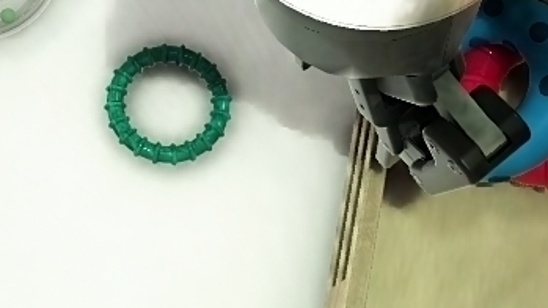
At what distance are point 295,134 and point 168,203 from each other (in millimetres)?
75

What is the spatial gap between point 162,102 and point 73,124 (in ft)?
0.151

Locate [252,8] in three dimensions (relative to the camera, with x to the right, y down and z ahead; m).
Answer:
(-0.012, -0.077, 0.536)

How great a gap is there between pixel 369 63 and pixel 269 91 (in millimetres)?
231

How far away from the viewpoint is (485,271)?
51.6 centimetres

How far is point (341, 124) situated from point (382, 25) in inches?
10.85

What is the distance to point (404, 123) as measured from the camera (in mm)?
384

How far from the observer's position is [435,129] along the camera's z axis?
0.331m

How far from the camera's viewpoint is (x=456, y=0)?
247mm

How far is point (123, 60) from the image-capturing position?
517 mm

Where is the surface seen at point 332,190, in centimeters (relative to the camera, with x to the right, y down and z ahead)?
(3.0, 1.9, 51.7)

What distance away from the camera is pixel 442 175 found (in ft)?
1.143

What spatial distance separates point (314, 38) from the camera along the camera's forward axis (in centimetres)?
28.8

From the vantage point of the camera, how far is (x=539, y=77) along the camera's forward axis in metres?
0.473
